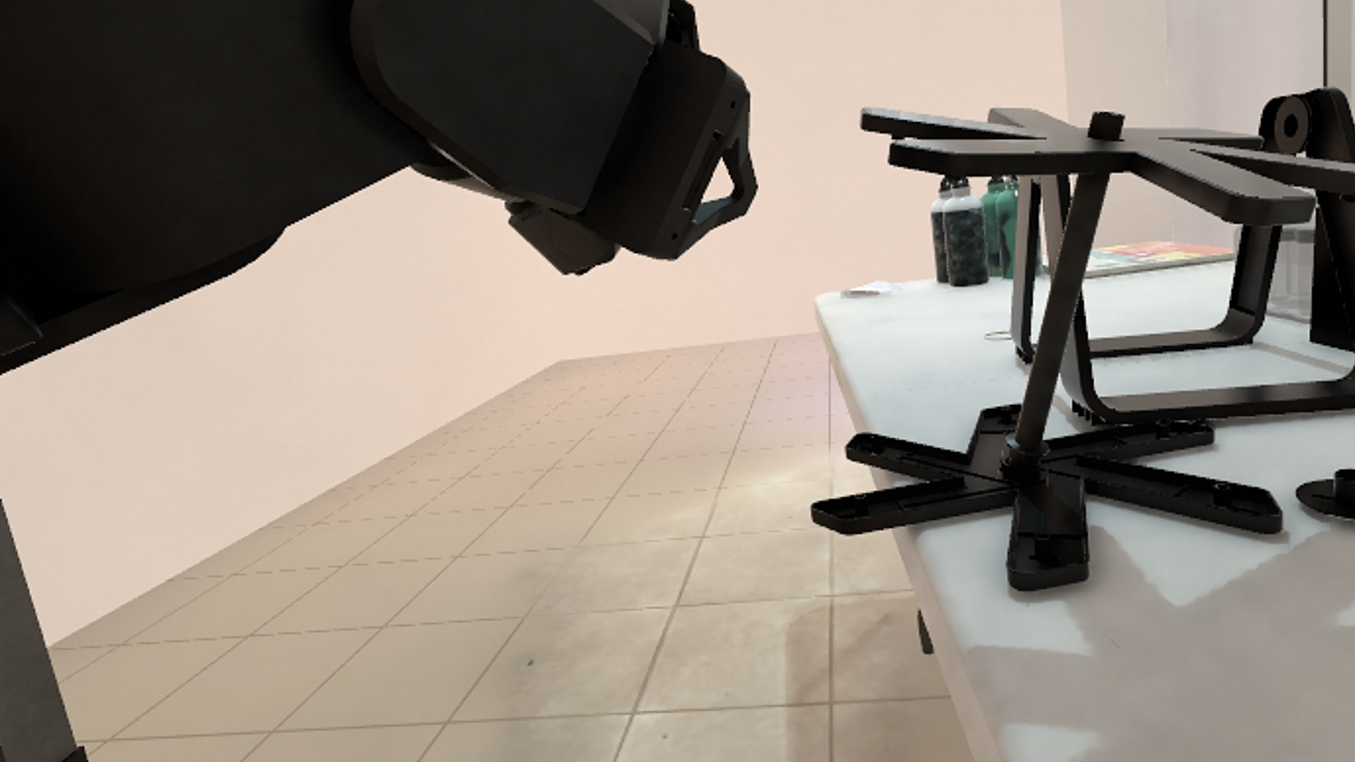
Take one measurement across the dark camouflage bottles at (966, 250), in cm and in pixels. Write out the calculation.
Physical size ≈ 18.1 cm
Opposite edges: (961, 188), (969, 286)
Size in pixels = sqrt((969 - 961)^2 + (286 - 188)^2) = 98 px
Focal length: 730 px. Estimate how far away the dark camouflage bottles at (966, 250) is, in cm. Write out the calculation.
Distance = focal length * physical size / size in pixels = 730 * 18.1 / 98 = 134.8 cm
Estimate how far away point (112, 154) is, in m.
0.128
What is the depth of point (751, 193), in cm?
32.1
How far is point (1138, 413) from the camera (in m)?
0.505
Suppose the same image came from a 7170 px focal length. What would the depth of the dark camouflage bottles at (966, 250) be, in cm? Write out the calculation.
Distance = focal length * physical size / size in pixels = 7170 * 18.1 / 98 = 1324.3 cm
